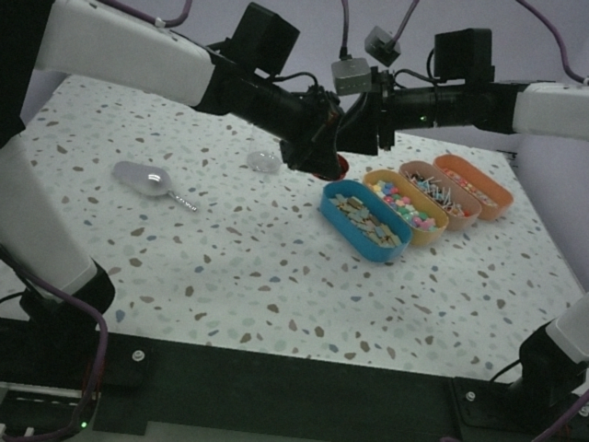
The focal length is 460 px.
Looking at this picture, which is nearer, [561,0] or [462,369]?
[462,369]

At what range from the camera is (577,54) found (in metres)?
1.100

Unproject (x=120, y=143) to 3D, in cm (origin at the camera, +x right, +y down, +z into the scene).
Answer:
(-34.8, -15.5, 92.4)

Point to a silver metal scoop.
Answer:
[143,180]

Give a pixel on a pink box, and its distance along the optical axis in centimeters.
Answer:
(426, 170), 104.0 centimeters

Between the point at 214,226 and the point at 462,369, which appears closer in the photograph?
the point at 462,369

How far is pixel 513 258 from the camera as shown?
917 mm

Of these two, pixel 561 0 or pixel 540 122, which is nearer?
pixel 540 122

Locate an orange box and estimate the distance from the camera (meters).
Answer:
[484,187], 1.056 meters

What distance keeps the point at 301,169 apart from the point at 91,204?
1.283 feet

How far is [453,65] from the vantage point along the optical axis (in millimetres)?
596

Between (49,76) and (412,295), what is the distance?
0.915 metres

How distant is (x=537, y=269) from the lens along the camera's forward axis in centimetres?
90.7

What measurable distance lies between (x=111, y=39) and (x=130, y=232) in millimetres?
453

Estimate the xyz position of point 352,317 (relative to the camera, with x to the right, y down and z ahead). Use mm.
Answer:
(90, 150, 722)

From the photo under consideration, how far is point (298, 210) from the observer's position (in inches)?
34.90

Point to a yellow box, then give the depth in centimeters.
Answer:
[441, 218], 91.2 centimeters

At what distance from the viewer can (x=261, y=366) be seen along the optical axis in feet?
2.049

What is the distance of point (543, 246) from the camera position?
0.967 metres

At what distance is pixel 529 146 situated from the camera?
1.222m

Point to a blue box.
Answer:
(353,188)

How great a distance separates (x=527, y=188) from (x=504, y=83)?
0.761 m
